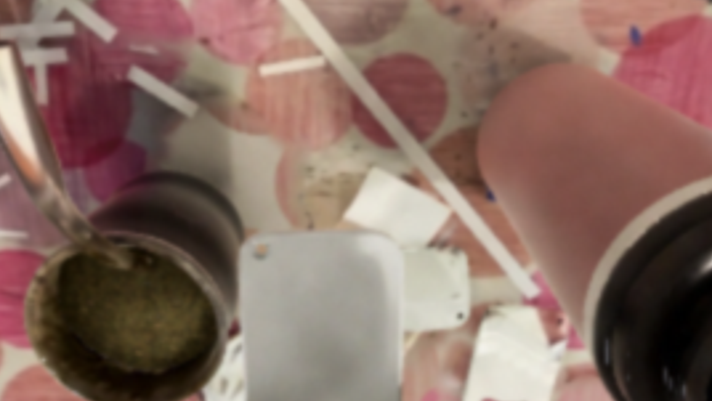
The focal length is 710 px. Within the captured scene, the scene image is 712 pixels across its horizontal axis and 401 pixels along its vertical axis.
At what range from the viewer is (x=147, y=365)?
0.998 feet

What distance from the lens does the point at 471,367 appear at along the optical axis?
1.285 ft

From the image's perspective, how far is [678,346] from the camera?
0.536 ft

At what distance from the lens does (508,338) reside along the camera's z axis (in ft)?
1.263

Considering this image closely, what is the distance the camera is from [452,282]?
1.218ft

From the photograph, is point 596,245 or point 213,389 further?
point 213,389

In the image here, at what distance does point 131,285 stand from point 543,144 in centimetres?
17.0

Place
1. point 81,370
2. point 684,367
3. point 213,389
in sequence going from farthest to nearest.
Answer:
point 213,389
point 81,370
point 684,367

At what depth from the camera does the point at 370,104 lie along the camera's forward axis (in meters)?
0.341

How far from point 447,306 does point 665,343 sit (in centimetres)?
20.7

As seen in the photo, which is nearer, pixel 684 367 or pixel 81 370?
pixel 684 367

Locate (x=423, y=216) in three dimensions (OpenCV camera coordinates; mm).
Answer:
(34, 8, 363)

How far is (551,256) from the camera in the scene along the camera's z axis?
0.226 metres

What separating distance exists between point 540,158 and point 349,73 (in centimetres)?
11.4

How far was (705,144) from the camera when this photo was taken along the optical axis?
0.205 metres

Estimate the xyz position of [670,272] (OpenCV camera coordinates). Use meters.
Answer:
(0.073, 0.017, 0.167)

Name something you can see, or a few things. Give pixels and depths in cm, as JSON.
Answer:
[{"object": "black mate cup", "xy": [139, 216], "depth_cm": 27.9}, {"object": "pink thermos", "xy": [623, 189], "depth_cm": 20.0}, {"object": "blank bottle opener", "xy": [312, 335], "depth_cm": 19.7}]

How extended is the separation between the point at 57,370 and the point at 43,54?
0.145 meters
